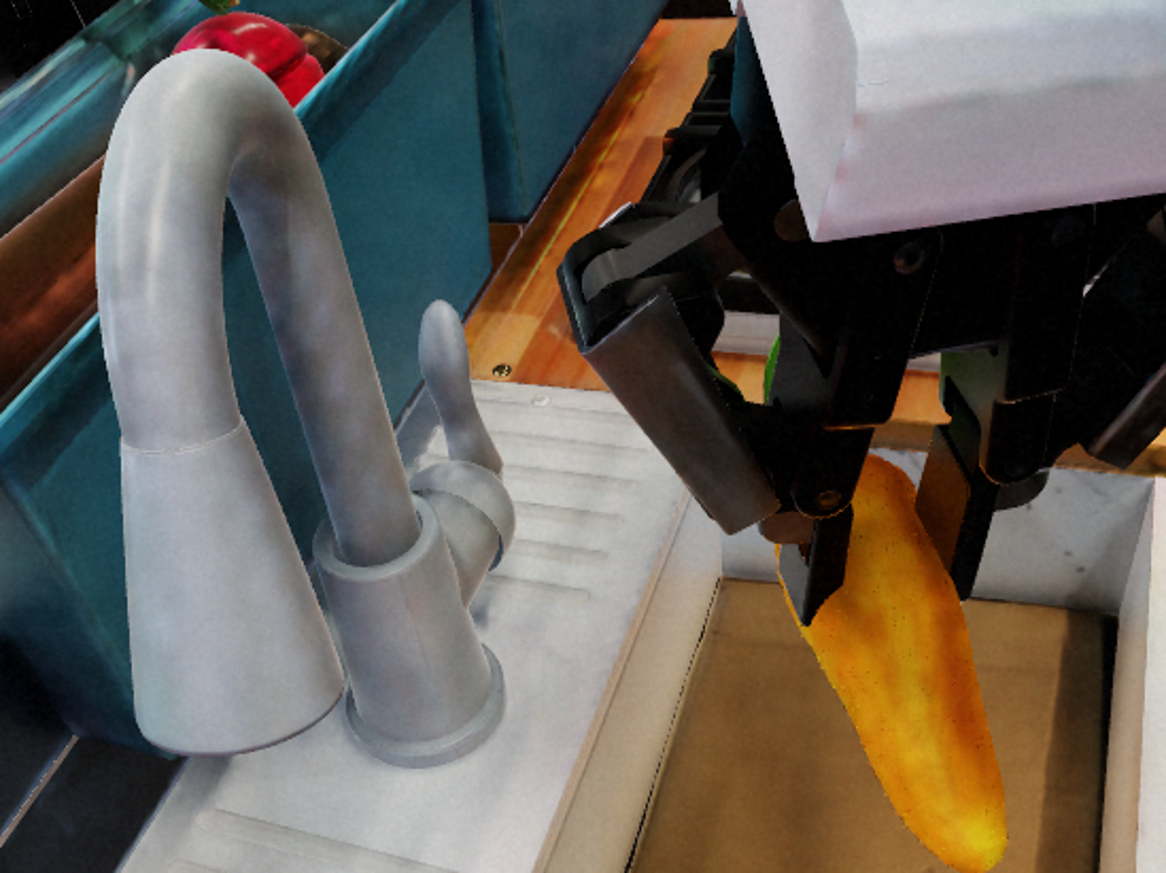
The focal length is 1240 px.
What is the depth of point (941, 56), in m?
0.093
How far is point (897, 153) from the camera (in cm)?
10.0
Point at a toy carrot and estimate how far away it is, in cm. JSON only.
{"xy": [897, 678], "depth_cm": 25.5}
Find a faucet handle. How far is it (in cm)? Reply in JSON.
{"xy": [434, 355], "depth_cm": 34.6}
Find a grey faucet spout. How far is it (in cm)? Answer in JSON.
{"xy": [213, 636], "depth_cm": 20.6}
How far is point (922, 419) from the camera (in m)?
0.437
